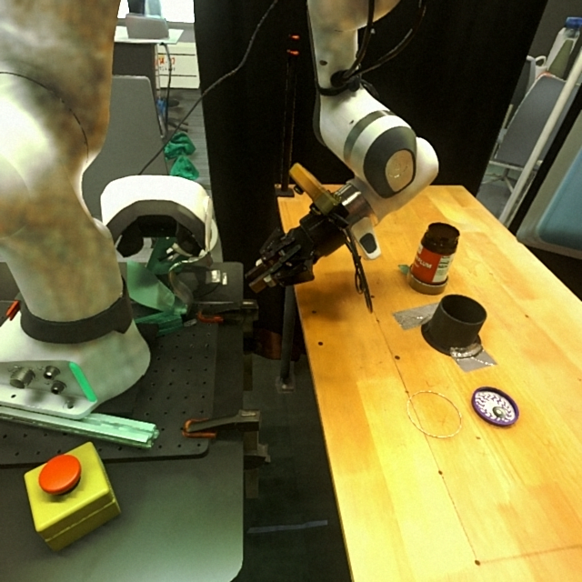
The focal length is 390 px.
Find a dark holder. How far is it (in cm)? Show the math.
Position in the image: (456, 327)
Edges: (438, 351), (476, 301)
Size in the image = √((476 − 438)² + (351 − 301)²) = 63 px
Physical size ≈ 11.4 cm
Depth = focal length × physical size / size in the image = 390 × 11.4 / 63 = 70.6 cm
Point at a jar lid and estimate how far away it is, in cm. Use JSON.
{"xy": [480, 395], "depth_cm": 61.7}
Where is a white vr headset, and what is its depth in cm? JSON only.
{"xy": [144, 200], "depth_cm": 61.9}
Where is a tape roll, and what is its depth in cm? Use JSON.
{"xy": [436, 290], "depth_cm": 79.3}
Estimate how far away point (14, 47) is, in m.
0.336
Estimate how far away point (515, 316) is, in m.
0.771
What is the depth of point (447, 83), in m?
1.092
